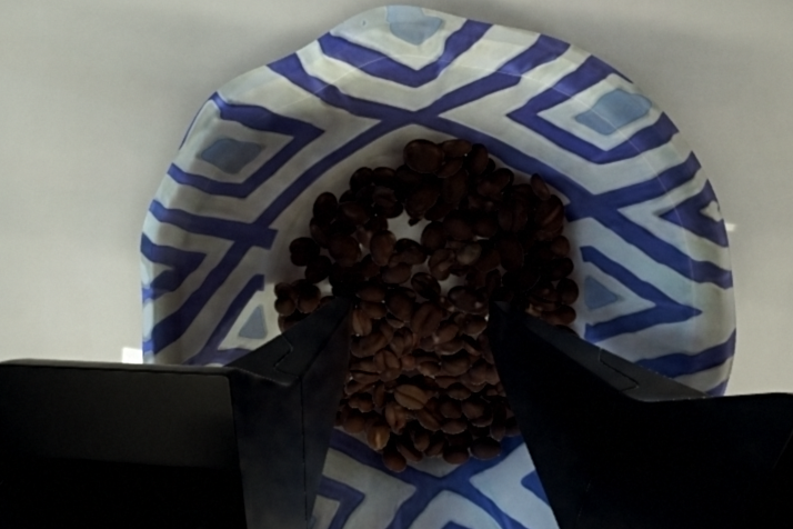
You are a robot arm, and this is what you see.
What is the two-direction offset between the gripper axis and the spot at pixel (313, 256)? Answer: 3.4 cm to the left and 1.5 cm up
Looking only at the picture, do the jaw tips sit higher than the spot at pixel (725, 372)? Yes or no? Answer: Yes
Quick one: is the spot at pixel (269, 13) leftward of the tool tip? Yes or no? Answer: Yes
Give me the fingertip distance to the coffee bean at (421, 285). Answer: 1.2 cm
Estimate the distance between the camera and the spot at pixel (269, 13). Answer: 11.2 cm
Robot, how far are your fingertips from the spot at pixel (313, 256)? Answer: 3.9 cm
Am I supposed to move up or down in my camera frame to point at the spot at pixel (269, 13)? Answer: Up
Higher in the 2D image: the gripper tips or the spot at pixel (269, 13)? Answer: The spot at pixel (269, 13)
